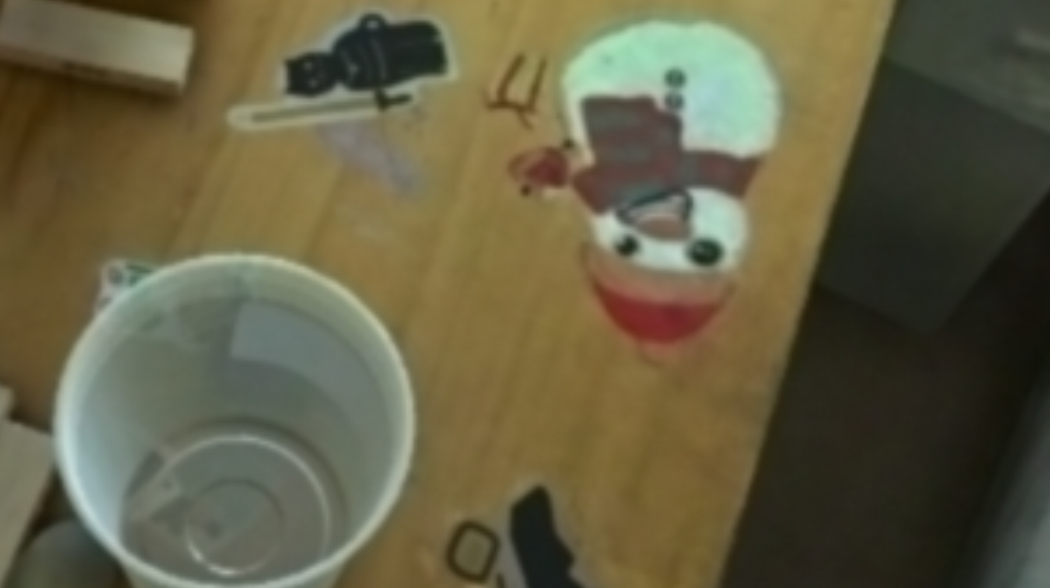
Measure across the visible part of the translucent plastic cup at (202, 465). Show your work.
True size ≈ 11.7 cm
Opposite edges: (112, 556), (363, 304)
Apparent size = √((363 - 112)² + (556 - 304)²) = 356 px
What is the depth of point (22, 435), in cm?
93.0
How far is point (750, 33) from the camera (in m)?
1.05
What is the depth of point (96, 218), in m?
0.98
